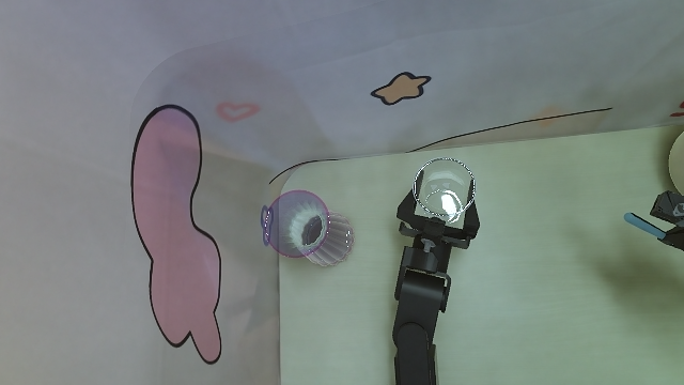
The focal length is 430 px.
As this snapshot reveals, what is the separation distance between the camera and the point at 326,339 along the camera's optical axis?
820 mm

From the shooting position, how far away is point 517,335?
2.475 feet

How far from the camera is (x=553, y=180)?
795 millimetres

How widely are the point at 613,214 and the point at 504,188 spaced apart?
186 millimetres

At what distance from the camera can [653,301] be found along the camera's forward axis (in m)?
0.72

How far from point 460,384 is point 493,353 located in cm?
7.9

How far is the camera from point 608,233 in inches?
29.84

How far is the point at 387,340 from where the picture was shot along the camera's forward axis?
79.7 cm

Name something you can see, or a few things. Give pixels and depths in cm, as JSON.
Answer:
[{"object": "translucent purple vase", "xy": [290, 231], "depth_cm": 70.8}, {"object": "sponge cup brush", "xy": [656, 231], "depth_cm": 54.7}]

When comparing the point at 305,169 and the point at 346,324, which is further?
the point at 305,169

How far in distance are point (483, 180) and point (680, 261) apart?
34.2 cm

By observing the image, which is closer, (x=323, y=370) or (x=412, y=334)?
(x=412, y=334)

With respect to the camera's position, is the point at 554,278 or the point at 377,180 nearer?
the point at 554,278

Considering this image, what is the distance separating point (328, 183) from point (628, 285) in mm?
562

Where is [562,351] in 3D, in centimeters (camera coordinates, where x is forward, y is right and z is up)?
(73.5, 37.4, -26.9)

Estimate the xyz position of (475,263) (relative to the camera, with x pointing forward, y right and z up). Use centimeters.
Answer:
(79.3, 24.3, -13.0)

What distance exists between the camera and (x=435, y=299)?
1.993 feet

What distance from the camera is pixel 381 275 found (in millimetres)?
823
